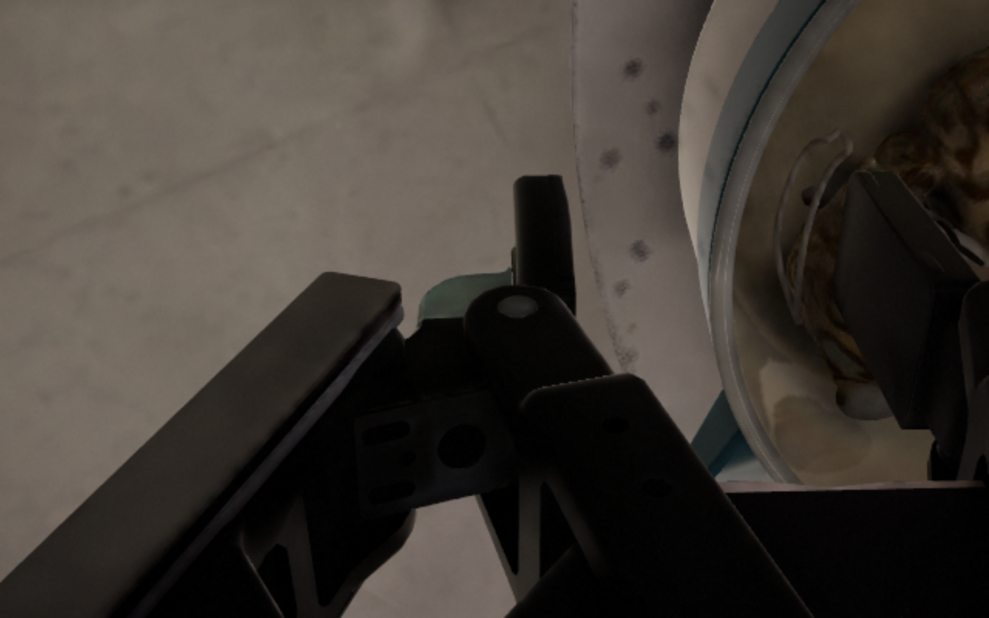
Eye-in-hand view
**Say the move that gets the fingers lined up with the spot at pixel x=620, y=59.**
Correction is 0.9 centimeters to the left and 1.3 centimeters up.

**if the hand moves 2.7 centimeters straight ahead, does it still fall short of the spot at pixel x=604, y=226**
Yes.

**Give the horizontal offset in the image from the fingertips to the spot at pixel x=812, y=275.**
Maybe 2.7 centimeters to the right.

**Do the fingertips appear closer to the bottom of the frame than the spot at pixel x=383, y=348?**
No.

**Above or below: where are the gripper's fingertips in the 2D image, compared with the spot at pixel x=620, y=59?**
The gripper's fingertips appear below the spot at pixel x=620, y=59 in the 2D image.

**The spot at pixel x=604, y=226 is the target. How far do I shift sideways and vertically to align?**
1.0 centimeters to the left and 2.0 centimeters down to line up with the spot at pixel x=604, y=226.

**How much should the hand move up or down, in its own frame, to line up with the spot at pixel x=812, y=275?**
The up/down offset of the spot at pixel x=812, y=275 from the tool axis, in the tool frame, is 2.2 centimeters down.

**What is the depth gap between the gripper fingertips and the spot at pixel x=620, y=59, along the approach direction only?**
Around 4.0 centimeters forward.

